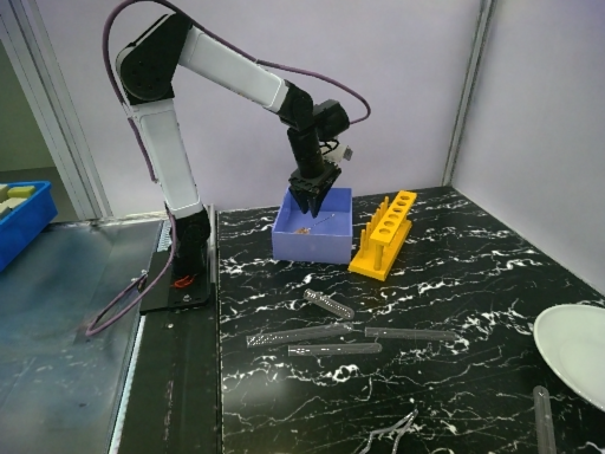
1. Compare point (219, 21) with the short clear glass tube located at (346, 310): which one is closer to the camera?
The short clear glass tube located at (346, 310), by the look of it.
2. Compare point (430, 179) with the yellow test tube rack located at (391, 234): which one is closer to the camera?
The yellow test tube rack located at (391, 234), by the look of it.
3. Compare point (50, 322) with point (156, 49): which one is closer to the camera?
Point (156, 49), by the look of it.
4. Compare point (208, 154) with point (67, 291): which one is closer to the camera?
Point (67, 291), by the look of it.
